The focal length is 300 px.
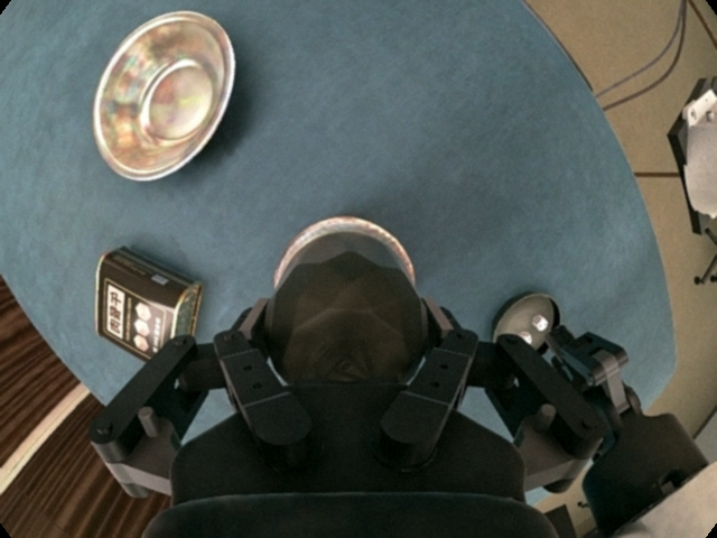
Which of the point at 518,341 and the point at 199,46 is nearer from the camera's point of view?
the point at 518,341

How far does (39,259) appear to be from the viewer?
0.23 metres

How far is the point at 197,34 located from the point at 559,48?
32.5 cm

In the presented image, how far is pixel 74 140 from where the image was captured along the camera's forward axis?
198 mm

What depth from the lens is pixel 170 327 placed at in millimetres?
209

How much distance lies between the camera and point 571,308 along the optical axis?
0.899 feet

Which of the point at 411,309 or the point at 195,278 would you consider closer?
the point at 411,309

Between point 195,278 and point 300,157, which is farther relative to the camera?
point 195,278

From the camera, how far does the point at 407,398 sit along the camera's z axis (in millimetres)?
64

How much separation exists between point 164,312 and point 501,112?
0.32 metres

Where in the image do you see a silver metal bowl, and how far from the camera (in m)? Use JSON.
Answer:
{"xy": [146, 131], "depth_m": 0.202}

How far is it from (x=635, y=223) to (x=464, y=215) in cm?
23.9

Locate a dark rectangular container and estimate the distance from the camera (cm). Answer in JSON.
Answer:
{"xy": [167, 296], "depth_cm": 20.5}

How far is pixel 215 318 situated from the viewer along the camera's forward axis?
26.0 centimetres

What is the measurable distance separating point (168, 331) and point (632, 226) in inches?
19.20

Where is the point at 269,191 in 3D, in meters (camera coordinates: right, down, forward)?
(-0.071, -0.062, 0.229)

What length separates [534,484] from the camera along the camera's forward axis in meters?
0.05

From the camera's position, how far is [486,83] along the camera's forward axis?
0.683 ft

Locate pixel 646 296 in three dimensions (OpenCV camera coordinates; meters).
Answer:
(0.394, 0.037, 0.279)
